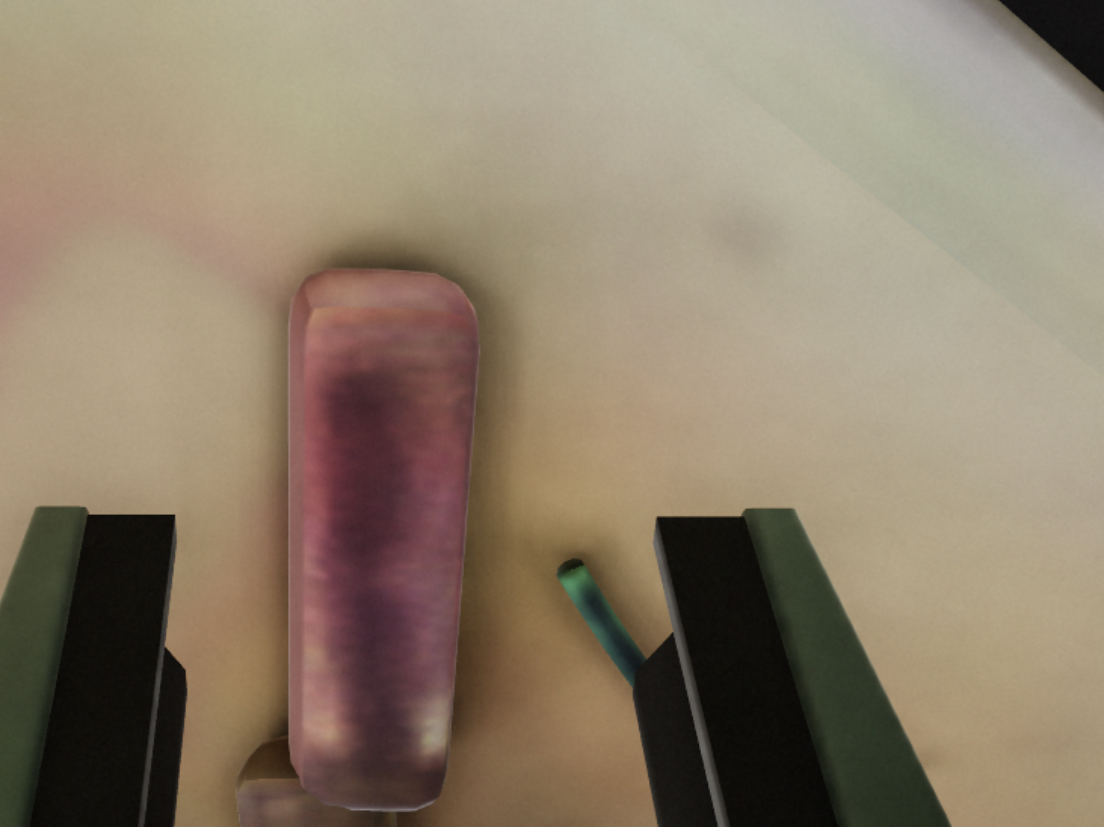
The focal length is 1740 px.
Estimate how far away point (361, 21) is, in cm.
15.6
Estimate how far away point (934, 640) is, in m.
0.200
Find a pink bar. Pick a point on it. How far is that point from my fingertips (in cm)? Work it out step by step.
Where the fingertips would meet: pixel (412, 598), depth ≈ 15.6 cm
Pink bar: pixel (384, 426), depth ≈ 17.0 cm
Forward = object depth − fingertip depth = 17.0 − 15.6 = 1.4 cm
Right of the fingertips ≈ -0.2 cm
Down from the fingertips ≈ -1.5 cm
Straight-line distance = √(forward² + right² + down²) = √(1.4² + (-0.2)² + (-1.5)²) = 2.1 cm
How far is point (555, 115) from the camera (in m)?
0.161
